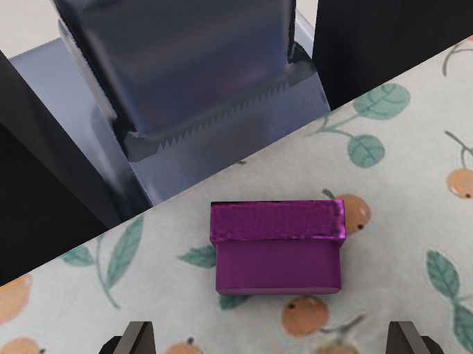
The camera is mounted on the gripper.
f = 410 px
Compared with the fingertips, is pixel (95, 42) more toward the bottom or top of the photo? Top.
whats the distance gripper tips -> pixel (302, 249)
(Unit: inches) 2 inches.
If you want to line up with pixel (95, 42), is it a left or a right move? Left.
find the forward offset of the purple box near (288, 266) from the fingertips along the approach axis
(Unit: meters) 0.04 meters.
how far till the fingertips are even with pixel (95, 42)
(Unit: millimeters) 212 millimeters.
